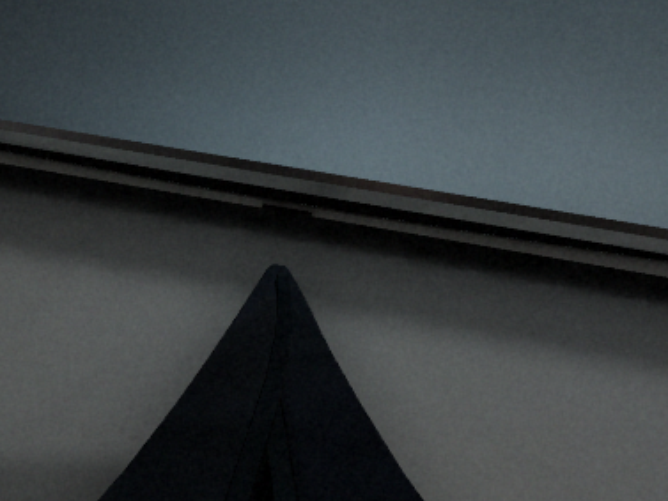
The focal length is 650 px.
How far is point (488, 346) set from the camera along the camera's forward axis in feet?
0.36

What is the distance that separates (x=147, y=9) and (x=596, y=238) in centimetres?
8.8

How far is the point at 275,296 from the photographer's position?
0.300ft

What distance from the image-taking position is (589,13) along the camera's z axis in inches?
4.77

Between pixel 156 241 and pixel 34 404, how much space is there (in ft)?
0.11

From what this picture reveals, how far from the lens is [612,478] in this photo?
9.9 cm

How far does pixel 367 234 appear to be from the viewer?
12.0cm

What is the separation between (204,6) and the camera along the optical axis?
0.389ft

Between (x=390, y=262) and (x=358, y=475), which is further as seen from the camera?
(x=390, y=262)

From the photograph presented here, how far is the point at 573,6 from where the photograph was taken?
0.12 meters

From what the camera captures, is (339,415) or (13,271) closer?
(339,415)

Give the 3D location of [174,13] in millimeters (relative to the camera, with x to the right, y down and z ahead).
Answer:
(-30, -44, 117)

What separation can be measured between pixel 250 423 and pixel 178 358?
41 millimetres

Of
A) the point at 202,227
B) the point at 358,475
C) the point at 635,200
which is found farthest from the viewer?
the point at 202,227

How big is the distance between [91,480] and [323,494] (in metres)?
0.05

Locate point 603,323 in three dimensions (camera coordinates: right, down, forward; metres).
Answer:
(0.046, 0.012, 0.113)

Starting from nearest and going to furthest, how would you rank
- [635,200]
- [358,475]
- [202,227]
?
1. [358,475]
2. [635,200]
3. [202,227]

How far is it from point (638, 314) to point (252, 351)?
0.234ft

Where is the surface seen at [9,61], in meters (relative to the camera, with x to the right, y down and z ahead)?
(-0.056, -0.033, 0.110)

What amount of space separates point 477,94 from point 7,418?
9.2 cm

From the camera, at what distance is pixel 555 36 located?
0.12m

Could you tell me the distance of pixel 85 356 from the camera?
10.5cm

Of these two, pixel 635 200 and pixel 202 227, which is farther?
pixel 202 227
